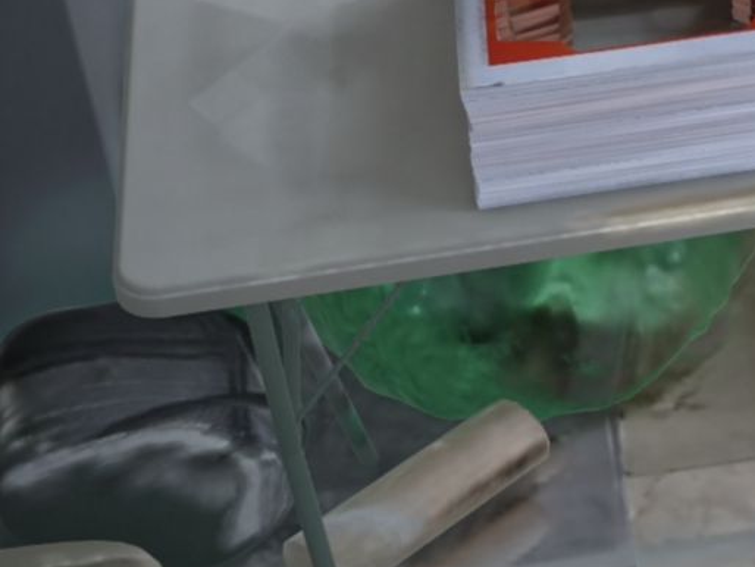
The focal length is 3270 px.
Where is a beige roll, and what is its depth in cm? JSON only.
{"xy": [454, 457], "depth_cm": 395.9}
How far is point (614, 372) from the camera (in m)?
4.099
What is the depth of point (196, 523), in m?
3.856
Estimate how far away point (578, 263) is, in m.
4.042
